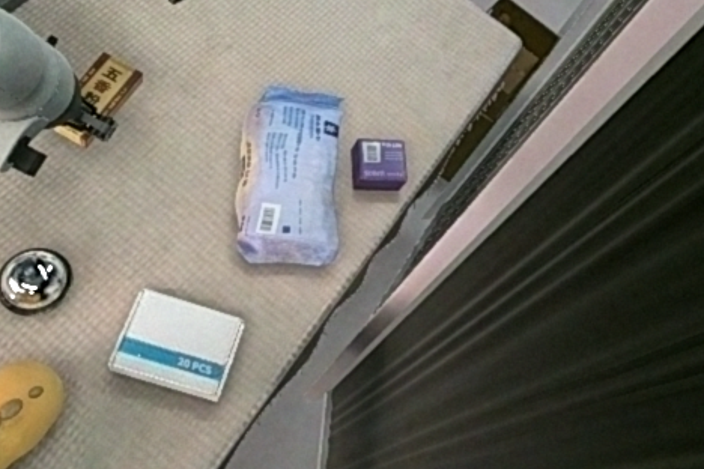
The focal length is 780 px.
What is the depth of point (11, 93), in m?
0.668
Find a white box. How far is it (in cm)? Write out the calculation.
Pixel: (155, 320)
Edge pixels: (123, 327), (231, 362)
Apparent span = √((231 - 123)² + (362 - 327)²) = 114 px
Real span ≈ 12.9 cm
Distance = focal length × real span / apparent span = 780 × 12.9 / 114 = 88.3 cm
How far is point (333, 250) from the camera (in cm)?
100.6
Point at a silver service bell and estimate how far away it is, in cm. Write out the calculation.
Pixel: (38, 268)
Edge pixels: (34, 248), (34, 316)
Apparent span = 316 - 248 = 68 px
Real span ≈ 8.0 cm
Distance = focal length × real span / apparent span = 780 × 8.0 / 68 = 91.8 cm
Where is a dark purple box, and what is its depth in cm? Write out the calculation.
Pixel: (376, 164)
Edge pixels: (352, 164), (405, 164)
Apparent span = 405 - 352 = 53 px
Real span ≈ 7.6 cm
Distance = focal length × real span / apparent span = 780 × 7.6 / 53 = 111.8 cm
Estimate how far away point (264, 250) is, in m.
0.997
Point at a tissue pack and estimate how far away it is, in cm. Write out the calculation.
Pixel: (300, 215)
Edge pixels: (240, 173), (335, 177)
Apparent span = √((335 - 240)² + (177 - 173)²) = 95 px
Real span ≈ 12.3 cm
Distance = focal length × real span / apparent span = 780 × 12.3 / 95 = 101.0 cm
